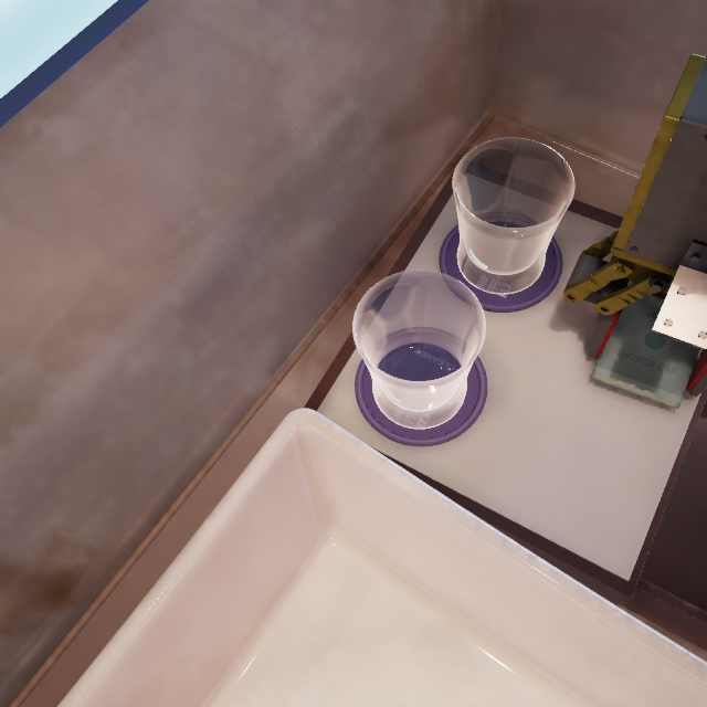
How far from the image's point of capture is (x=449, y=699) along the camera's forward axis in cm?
43.3

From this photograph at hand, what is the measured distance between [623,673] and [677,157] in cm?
25.9

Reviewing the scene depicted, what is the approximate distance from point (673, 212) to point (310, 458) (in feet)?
0.77

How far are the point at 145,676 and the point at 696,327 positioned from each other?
1.088 ft

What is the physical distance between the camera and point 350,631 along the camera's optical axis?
0.46 meters

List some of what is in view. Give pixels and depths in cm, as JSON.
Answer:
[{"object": "clear glass", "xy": [500, 211], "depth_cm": 51.2}]

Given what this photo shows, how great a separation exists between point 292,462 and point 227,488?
166 mm

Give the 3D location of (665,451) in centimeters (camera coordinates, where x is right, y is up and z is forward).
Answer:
(19.6, -6.1, 44.5)

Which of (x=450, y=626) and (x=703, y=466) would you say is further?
(x=703, y=466)

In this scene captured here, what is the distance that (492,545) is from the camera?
1.193 feet

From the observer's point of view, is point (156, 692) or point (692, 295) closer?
point (692, 295)

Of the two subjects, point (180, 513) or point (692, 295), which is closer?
point (692, 295)

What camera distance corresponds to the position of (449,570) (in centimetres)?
41.6

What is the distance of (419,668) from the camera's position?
442 mm

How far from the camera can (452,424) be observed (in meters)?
0.46

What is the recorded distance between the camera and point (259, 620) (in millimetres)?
454

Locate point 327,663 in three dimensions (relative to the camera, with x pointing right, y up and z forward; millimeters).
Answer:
(-16, -195, 448)

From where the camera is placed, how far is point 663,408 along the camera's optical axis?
1.503 ft
